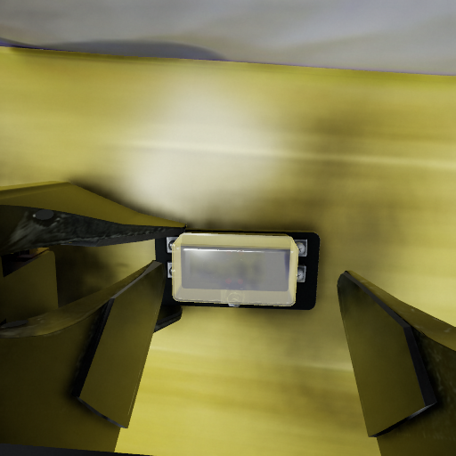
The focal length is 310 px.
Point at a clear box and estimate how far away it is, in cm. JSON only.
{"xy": [219, 258], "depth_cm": 15.9}
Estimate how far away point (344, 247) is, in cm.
19.2
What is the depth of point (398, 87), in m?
0.172
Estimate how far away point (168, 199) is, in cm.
19.2
